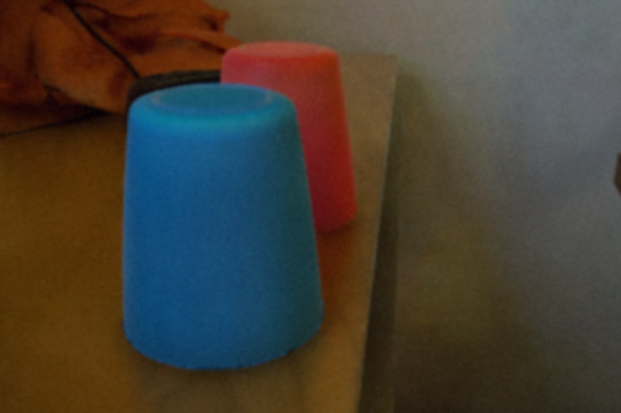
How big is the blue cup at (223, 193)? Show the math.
Actual span ≈ 9.9 cm
Endpoints: (223, 83), (223, 368)
Apparent span = 368 - 83 = 285 px
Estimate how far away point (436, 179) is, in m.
0.914
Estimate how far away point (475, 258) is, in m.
0.947
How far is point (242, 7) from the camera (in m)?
0.867
